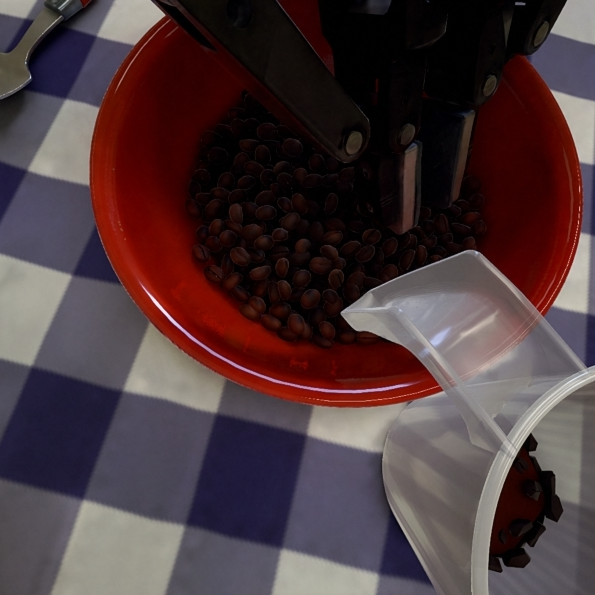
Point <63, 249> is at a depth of 15.2 cm.
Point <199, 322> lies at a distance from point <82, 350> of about 7.7 cm.
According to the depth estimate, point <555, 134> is 11.6 cm from the camera.
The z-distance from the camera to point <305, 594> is 12.8 cm.
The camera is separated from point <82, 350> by 14.3 cm.
